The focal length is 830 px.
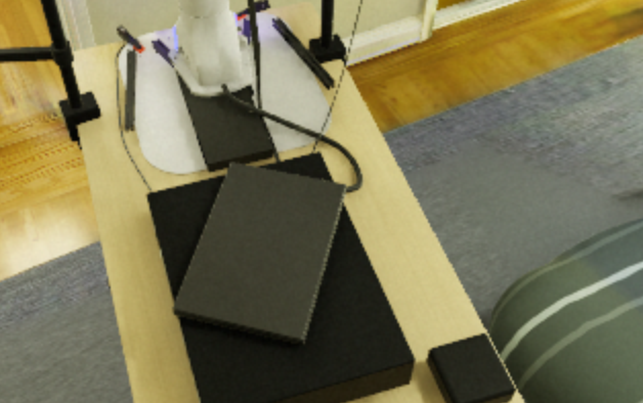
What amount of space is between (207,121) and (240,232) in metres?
0.37

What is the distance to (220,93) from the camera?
181.3 cm

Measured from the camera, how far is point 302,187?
156.6 cm

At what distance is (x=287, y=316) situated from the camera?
1.40m

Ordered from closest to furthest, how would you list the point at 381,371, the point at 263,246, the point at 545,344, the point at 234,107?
the point at 381,371, the point at 263,246, the point at 234,107, the point at 545,344

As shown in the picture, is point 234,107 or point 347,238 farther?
point 234,107

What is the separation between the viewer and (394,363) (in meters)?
1.37

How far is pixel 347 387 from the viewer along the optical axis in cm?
137.4

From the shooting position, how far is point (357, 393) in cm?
140.6

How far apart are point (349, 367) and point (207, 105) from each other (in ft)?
2.33

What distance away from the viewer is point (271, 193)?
5.102 ft

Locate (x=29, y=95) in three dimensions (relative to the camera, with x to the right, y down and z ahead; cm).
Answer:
(-112.0, -40.8, 309.8)

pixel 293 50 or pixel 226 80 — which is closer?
pixel 226 80

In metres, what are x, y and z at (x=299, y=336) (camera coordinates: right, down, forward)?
(-0.036, 0.221, 1.372)

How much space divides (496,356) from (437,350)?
3.87 inches

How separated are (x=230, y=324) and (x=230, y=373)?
0.274 feet

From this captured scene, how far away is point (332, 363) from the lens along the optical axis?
4.493ft

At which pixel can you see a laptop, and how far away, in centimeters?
[254, 240], 148.8 centimeters
